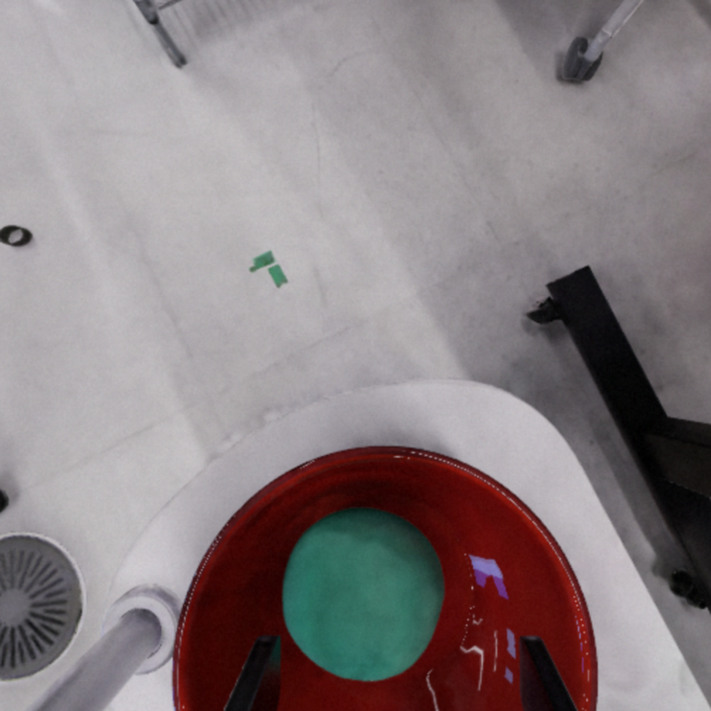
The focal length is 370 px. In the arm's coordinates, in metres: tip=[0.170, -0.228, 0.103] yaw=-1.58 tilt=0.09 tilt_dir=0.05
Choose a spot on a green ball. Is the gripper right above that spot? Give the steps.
Green ball: pixel (337, 587)
Going straight down, the gripper lands at: (397, 630)
Offset right in the image ~ -0.022 m
Offset up in the image ~ 0.014 m
Image right, in the arm's axes = (cos(yaw), sin(yaw)) = (cos(-1.58), sin(-1.58)) = (-0.009, -1.000)
Image up, in the arm's axes = (-sin(yaw), cos(yaw)) = (1.000, -0.009)
Move = offset right * image right + offset up * image up = -0.022 * (-0.009, -1.000) + 0.014 * (1.000, -0.009) = (0.014, 0.022) m
Target = tip + move = (0.170, -0.228) + (0.014, 0.022) = (0.184, -0.206) m
Length of the move = sqrt(0.014**2 + 0.022**2) = 0.026 m
Lined up (within 0.02 m)? 0.026 >= 0.02, so no
